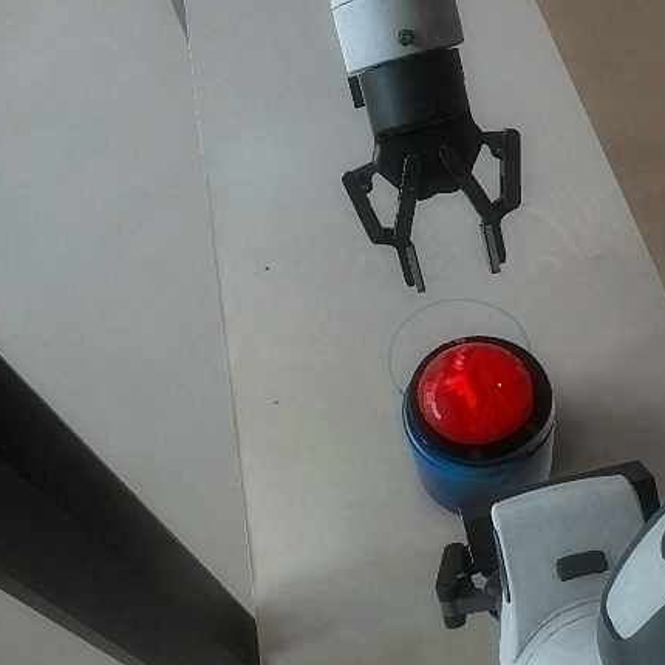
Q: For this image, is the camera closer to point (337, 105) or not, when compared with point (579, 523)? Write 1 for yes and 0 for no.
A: 0
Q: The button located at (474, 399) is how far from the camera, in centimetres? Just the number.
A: 63.1
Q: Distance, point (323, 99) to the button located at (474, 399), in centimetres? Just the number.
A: 47.5
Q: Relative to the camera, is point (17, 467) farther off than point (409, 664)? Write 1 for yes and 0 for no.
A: 0
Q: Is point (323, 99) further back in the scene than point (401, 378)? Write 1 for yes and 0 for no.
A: 1
